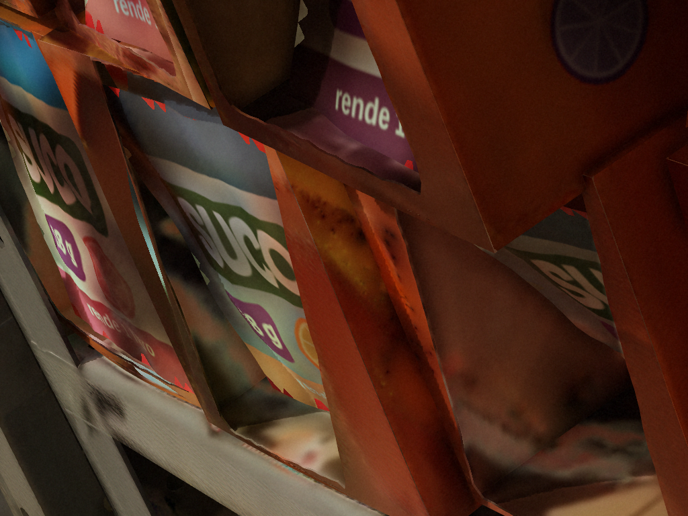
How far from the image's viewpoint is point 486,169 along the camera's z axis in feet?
1.34

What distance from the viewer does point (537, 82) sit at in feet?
1.34

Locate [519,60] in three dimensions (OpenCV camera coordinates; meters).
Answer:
(0.028, -0.031, 0.406)

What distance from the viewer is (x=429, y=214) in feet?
1.40

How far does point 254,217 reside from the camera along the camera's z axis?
1.734 ft

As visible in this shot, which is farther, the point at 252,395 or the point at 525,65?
the point at 252,395

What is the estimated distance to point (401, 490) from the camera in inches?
21.09

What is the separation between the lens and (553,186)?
0.42 m

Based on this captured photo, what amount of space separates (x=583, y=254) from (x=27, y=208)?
0.23 m

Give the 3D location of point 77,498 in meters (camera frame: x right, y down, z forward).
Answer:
(-0.075, 0.068, 0.723)

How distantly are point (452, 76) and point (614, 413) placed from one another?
16.0 cm

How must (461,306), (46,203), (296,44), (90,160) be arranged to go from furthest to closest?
(46,203) → (90,160) → (461,306) → (296,44)

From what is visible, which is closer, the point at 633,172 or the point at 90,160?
the point at 633,172

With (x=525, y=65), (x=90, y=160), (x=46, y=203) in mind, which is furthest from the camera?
(x=46, y=203)

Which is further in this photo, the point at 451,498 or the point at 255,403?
the point at 255,403

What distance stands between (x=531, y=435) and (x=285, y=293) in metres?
0.06

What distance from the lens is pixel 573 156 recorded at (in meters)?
0.42

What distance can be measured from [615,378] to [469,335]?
4.1 cm

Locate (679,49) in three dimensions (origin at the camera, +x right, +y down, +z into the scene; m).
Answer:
(0.055, -0.034, 0.422)

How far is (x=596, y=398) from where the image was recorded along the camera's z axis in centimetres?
54.5

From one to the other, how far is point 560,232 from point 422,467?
0.08 metres

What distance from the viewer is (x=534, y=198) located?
41.4 centimetres

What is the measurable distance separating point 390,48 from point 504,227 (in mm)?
35
